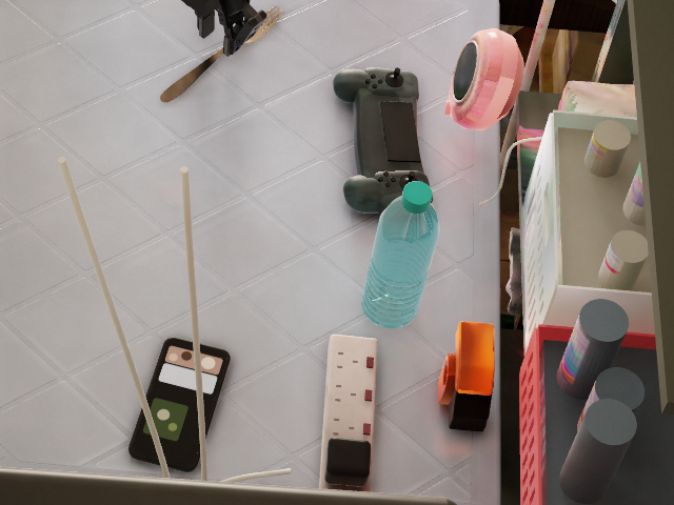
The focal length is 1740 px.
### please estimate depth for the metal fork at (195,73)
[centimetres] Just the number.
222

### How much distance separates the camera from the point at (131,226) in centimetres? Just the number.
208

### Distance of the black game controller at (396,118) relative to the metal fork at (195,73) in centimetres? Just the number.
26

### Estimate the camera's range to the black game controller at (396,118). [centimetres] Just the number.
218

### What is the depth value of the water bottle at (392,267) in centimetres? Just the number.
193

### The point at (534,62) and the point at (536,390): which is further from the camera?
point at (534,62)

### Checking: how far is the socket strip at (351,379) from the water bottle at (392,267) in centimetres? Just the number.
14

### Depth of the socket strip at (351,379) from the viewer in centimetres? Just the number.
197

